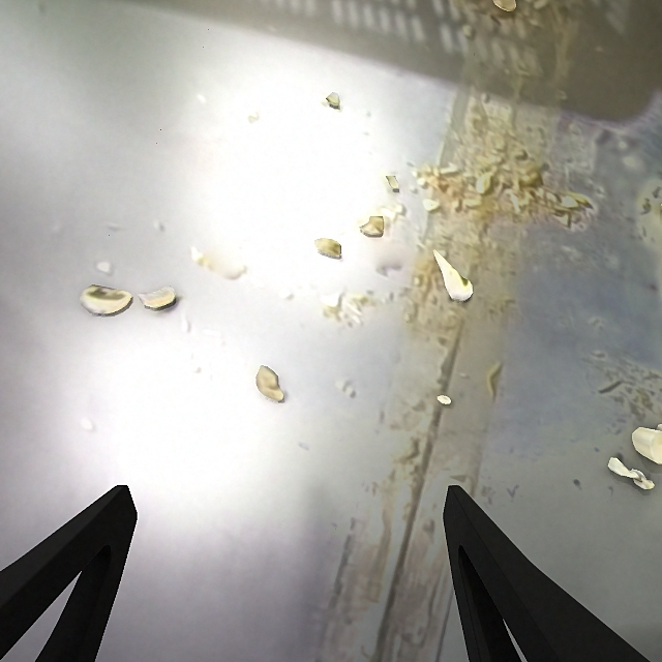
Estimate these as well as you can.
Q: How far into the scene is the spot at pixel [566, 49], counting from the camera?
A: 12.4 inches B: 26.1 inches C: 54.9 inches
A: A
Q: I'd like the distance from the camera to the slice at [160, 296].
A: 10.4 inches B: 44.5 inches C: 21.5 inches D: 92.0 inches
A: A
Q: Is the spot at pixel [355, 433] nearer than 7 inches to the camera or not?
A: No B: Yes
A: A
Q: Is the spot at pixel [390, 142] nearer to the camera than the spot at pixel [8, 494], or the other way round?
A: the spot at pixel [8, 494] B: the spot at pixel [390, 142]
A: A
